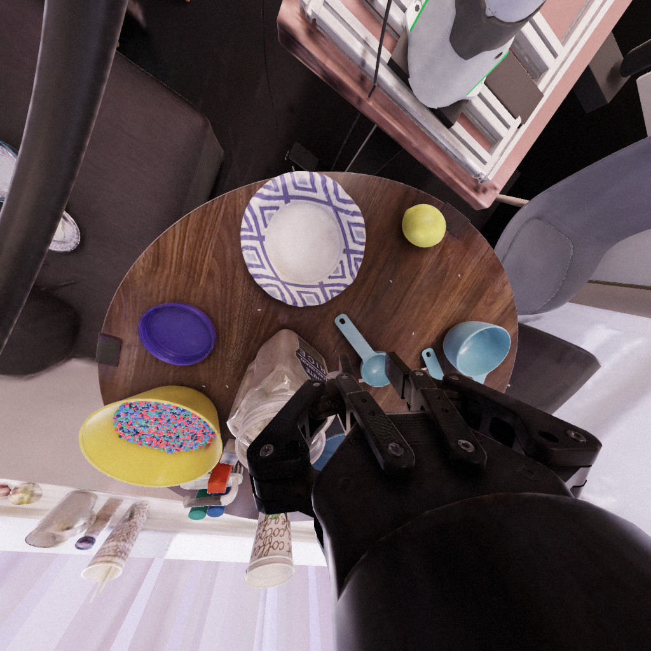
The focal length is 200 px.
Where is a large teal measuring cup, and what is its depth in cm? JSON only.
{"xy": [491, 341], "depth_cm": 33.9}
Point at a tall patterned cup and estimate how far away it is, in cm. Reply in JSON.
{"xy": [123, 533], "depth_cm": 58.2}
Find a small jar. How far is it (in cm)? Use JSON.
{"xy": [103, 521], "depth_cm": 59.1}
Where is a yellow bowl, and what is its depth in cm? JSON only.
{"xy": [98, 441], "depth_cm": 27.7}
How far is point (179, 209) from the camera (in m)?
0.801
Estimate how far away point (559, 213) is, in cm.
99.9
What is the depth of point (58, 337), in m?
0.800
